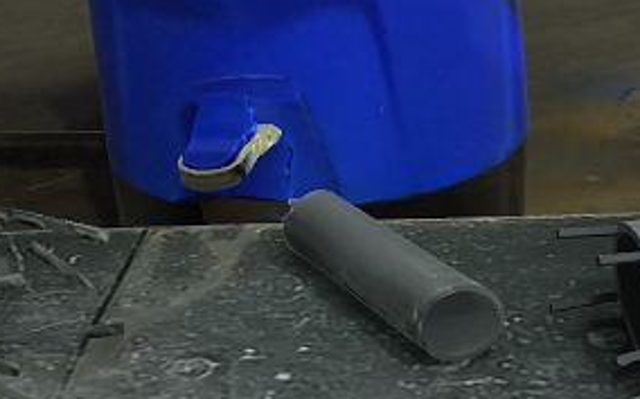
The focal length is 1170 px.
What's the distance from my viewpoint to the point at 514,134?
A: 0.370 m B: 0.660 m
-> B
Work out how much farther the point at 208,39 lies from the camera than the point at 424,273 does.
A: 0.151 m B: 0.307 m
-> B
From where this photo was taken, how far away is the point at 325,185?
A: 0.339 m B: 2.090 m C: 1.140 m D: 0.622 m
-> D
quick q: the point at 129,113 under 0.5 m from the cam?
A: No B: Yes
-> A
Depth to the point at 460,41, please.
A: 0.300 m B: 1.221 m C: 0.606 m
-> C
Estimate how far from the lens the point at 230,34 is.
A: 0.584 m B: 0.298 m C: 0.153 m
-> A
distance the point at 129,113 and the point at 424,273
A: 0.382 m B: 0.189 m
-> A
